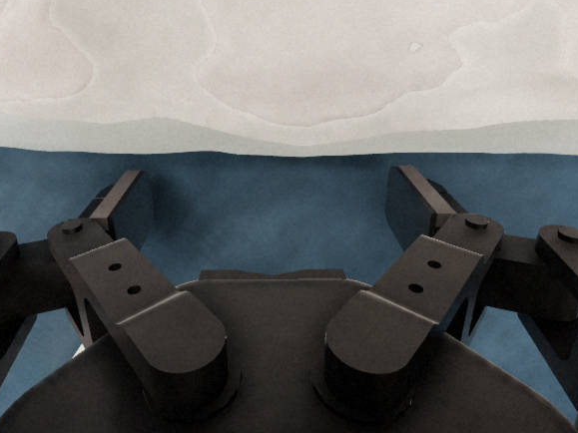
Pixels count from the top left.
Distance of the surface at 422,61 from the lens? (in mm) about 106 millimeters
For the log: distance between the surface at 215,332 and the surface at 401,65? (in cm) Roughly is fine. about 8 centimeters
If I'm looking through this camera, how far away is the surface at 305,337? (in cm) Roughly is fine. about 7 centimeters
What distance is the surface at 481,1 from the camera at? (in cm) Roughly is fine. about 10 centimeters
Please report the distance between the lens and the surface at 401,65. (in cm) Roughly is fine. about 11 centimeters
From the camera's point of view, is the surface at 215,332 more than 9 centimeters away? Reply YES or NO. NO
